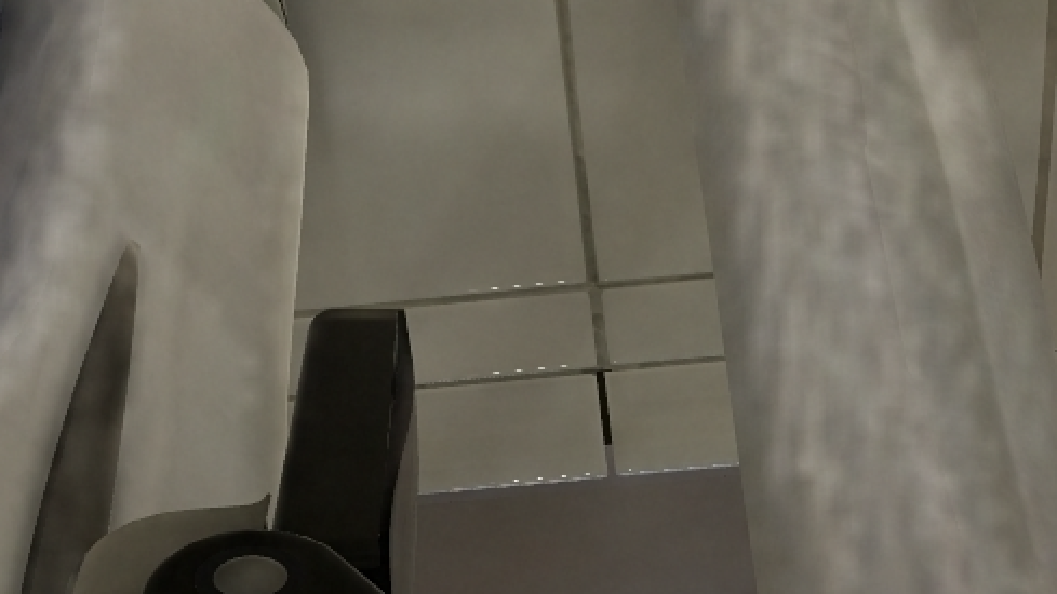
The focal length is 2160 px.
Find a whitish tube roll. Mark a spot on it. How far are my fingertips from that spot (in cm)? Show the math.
Where the fingertips would meet: at (865, 369), depth: about 17.1 cm
Whitish tube roll: at (939, 586), depth: about 30.0 cm
Forward = object depth - fingertip depth = 30.0 - 17.1 = 12.9 cm
Right of the fingertips: about 3.1 cm
Down from the fingertips: about 4.4 cm
Distance = sqrt(forward^2 + right^2 + down^2) = sqrt(12.9^2 + 3.1^2 + 4.4^2) = 14.0 cm
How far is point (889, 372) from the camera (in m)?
0.330
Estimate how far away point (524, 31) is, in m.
0.490
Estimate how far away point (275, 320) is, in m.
0.391
